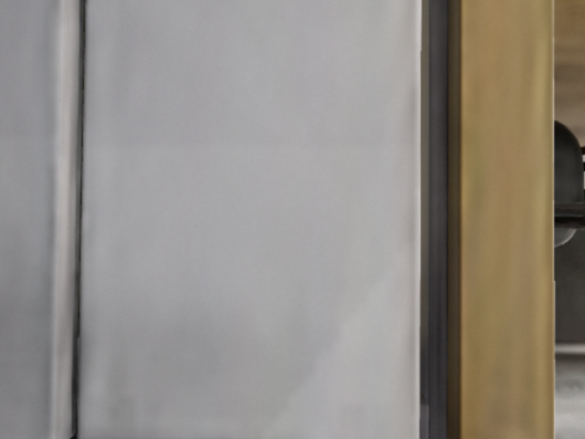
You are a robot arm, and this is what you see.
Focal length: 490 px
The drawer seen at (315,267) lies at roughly 20.0 cm from the camera.
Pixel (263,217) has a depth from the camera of 20.1 cm.
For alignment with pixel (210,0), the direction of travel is left.
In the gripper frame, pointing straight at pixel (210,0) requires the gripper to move up.
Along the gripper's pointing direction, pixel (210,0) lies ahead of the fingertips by 12.0 cm.
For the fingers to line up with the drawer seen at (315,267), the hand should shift 1.0 cm to the right.
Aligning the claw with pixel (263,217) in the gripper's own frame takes 1.1 cm to the left and 2.5 cm up.
